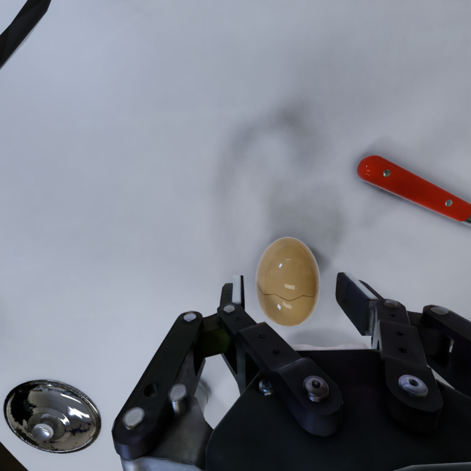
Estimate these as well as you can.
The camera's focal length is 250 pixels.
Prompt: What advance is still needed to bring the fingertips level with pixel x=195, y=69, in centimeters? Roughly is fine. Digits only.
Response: 3

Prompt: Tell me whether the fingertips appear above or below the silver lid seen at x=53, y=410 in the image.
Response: Above

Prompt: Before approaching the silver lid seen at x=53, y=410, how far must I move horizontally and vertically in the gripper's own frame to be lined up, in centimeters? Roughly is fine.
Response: left 21 / down 14

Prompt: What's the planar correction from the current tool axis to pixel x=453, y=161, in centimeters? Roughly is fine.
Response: right 12 / up 8

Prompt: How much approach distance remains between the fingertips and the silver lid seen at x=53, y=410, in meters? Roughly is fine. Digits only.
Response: 0.02

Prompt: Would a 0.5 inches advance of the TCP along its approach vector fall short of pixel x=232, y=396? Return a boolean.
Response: True

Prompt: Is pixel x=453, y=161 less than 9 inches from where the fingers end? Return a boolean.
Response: True

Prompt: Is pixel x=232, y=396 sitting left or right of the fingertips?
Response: left

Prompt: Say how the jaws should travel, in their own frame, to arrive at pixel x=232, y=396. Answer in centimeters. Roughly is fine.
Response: left 4 / down 13 / forward 3

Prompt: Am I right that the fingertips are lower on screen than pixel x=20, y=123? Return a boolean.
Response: True

